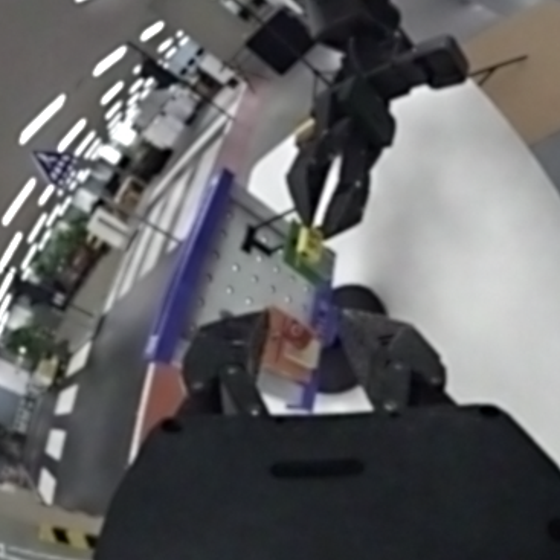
[INFO] the rail @ (202, 225) offset left or right of the jaws: 86 millimeters left
[INFO] planar TCP move to pixel (154, 351): 111 millimeters left / 44 millimeters down
[INFO] delta to pixel (485, 399) (gripper frame): 173 millimeters right / 99 millimeters down / 38 millimeters forward
[INFO] fingertips → pixel (362, 267): 279 millimeters
[INFO] the rail @ (202, 225) offset above or below gripper aim (wrist camera): 46 millimeters up
